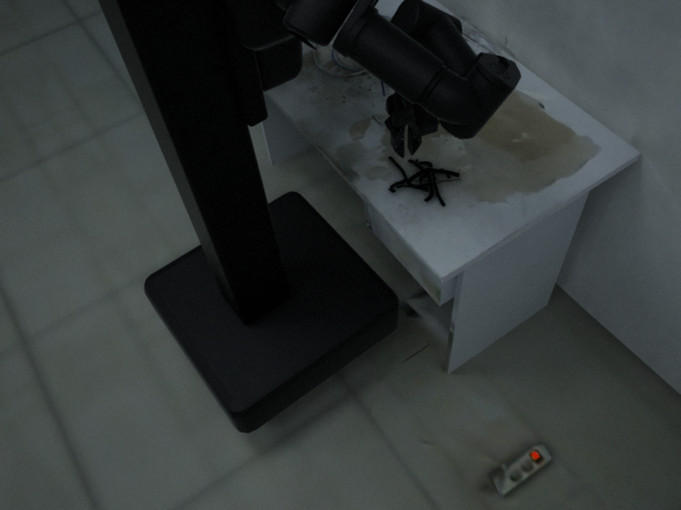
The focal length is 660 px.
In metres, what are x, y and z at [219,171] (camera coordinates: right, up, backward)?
(-0.261, 0.179, -1.427)

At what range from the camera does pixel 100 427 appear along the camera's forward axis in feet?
6.758

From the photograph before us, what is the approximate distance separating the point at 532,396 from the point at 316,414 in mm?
660

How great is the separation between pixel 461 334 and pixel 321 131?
2.280ft

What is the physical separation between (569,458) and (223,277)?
1110 millimetres

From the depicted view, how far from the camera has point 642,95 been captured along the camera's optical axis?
4.956ft

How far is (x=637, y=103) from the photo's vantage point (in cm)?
153.3

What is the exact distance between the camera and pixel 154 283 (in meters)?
2.029

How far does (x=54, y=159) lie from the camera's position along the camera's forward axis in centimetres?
273.5

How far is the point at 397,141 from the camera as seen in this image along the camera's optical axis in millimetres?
1514

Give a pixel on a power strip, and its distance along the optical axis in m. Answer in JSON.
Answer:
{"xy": [510, 469], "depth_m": 1.867}

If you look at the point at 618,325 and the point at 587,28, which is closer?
the point at 587,28

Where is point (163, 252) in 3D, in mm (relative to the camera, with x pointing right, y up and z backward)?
(-645, 9, -2425)

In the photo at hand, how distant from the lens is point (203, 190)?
1.435 meters

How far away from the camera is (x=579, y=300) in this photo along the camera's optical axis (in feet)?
7.113

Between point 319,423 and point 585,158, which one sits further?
point 319,423

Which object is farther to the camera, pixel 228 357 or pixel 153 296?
pixel 153 296

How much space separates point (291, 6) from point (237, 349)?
1.063 metres
